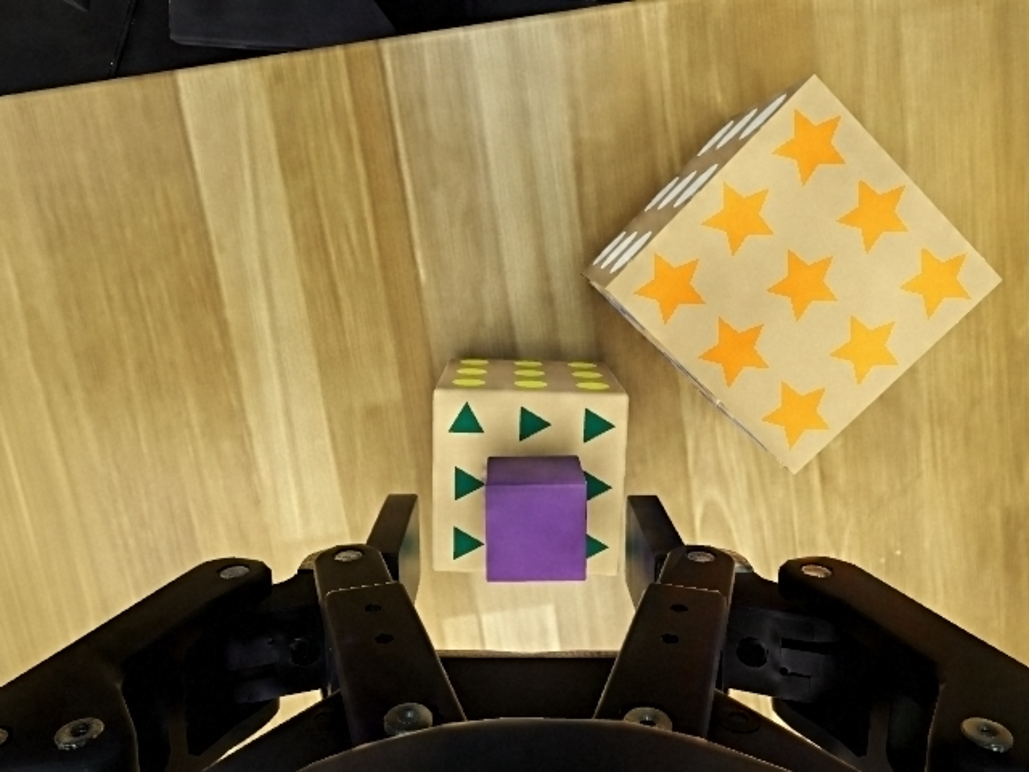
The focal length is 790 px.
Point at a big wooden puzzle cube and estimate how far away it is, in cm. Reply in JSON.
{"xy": [756, 311], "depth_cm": 19.5}
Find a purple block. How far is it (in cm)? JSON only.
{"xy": [547, 488], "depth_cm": 19.3}
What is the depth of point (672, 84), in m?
0.251
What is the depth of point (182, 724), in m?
0.115
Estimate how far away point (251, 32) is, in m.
0.874
